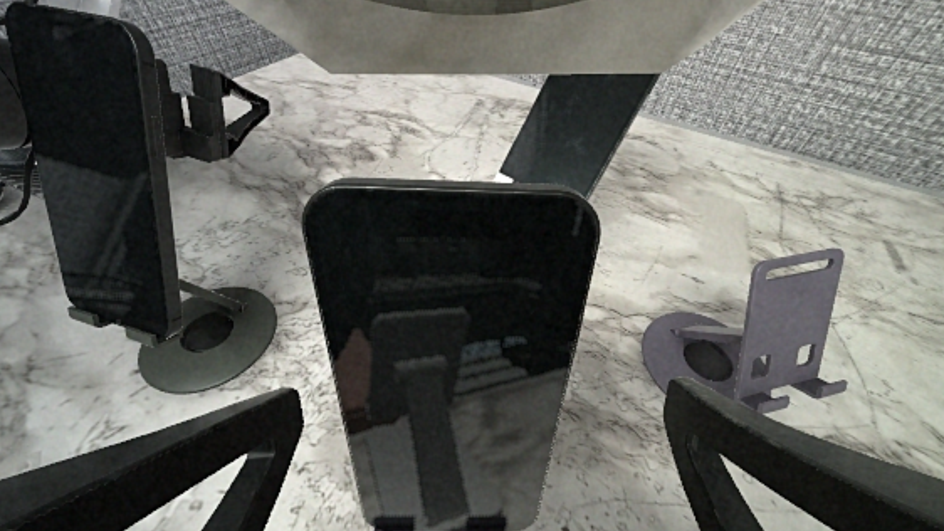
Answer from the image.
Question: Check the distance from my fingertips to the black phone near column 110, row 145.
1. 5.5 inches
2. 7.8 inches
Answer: 2.

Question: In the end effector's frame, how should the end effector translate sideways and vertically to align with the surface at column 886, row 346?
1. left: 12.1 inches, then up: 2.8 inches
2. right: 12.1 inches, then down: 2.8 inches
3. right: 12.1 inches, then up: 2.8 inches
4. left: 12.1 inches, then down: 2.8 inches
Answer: 2.

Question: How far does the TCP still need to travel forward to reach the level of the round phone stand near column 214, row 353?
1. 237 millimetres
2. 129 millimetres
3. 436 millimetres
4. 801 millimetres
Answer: 2.

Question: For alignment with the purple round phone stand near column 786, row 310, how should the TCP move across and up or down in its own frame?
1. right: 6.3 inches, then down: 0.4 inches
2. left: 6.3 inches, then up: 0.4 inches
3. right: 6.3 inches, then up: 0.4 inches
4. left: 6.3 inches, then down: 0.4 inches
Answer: 1.

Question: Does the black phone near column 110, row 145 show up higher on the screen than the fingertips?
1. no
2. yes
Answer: 2.

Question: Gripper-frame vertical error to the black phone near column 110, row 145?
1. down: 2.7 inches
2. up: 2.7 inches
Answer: 2.

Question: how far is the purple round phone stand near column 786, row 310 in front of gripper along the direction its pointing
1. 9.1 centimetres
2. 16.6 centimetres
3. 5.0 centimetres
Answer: 1.

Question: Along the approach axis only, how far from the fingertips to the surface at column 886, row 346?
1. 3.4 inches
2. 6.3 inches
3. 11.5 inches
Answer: 2.

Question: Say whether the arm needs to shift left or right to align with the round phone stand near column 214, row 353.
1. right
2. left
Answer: 2.

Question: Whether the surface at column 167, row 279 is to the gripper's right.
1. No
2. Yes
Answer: 1.

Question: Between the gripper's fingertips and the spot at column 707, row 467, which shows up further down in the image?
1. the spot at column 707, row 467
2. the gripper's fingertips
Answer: 1.

